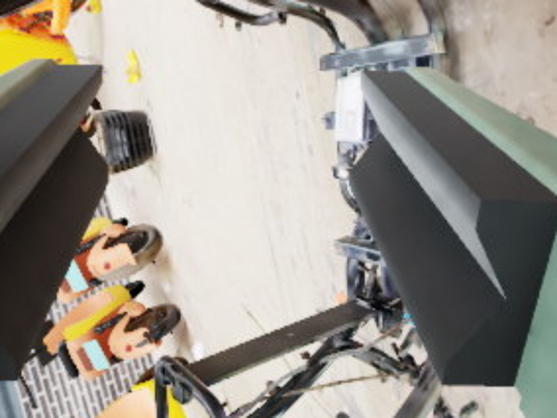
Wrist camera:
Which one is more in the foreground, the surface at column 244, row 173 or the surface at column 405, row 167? The surface at column 405, row 167.
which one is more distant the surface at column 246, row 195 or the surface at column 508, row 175 The surface at column 246, row 195.
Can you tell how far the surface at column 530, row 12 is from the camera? Approximately 650 millimeters.
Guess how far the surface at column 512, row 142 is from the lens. Approximately 65 millimeters.
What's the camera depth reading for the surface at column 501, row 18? Approximately 687 millimeters.
